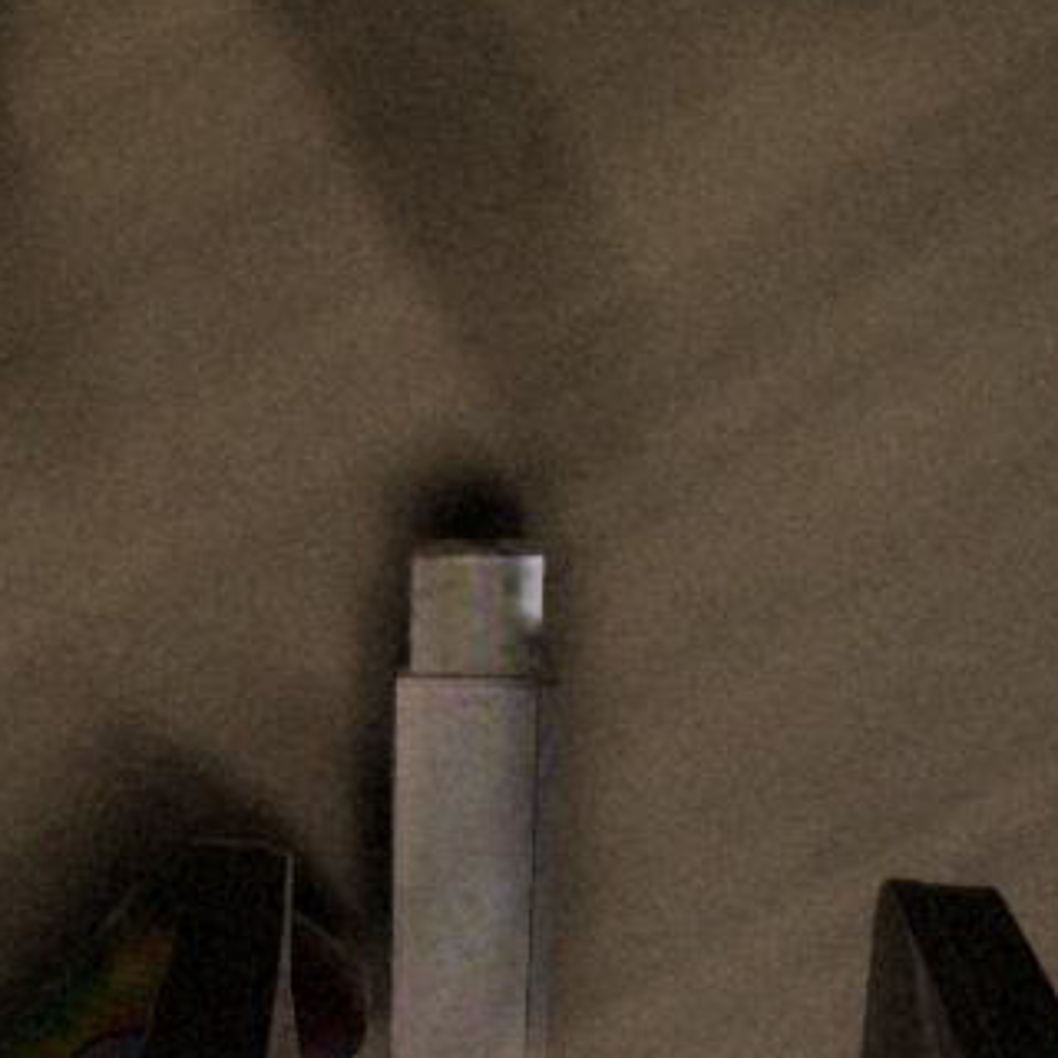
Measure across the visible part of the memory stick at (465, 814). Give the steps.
Actual span ≈ 1.5 cm
Edges: (390, 812), (555, 817)
Span in the image = √((555 - 390)² + (817 - 812)²) = 165 px
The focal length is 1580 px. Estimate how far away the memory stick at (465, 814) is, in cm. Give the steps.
Distance = focal length · actual span / span in the image = 1580 · 1.5 / 165 = 14.4 cm
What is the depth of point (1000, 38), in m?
0.14
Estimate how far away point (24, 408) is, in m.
0.14
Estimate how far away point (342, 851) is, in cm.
15.2
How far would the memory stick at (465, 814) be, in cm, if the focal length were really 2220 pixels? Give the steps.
Distance = focal length · actual span / span in the image = 2220 · 1.5 / 165 = 20.2 cm
